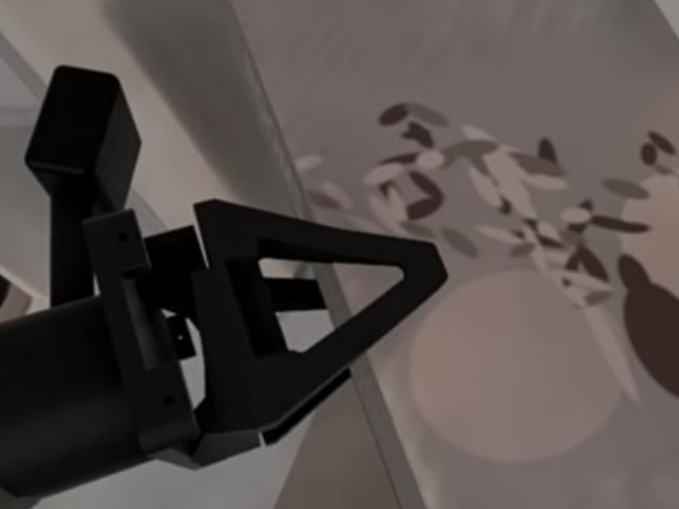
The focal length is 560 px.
i need the depth for the grey book located at (569, 469)
Answer in cm. Number only. Answer: 16.3
How much more distant from the viewpoint is the surface at (311, 3) than the surface at (77, 385), in cm? Number only. Answer: 7.4
Depth of the surface at (370, 498) from the viewer, in cm? Number only. Answer: 30.4
The surface at (83, 136): how much farther than the surface at (62, 382), in cm? Number only. Answer: 4.0
what is distance of the surface at (659, 379) to the camera
Answer in cm. Number only. Answer: 17.8
Report the depth value at the surface at (428, 322). Answer in cm. Number only. Answer: 17.8
What is the distance between the surface at (428, 322) and the grey book located at (569, 469), measured point to point, in cm? Number only. Answer: 6.0
dist the surface at (311, 3) to the surface at (370, 498), in cm? Number only. Answer: 24.6
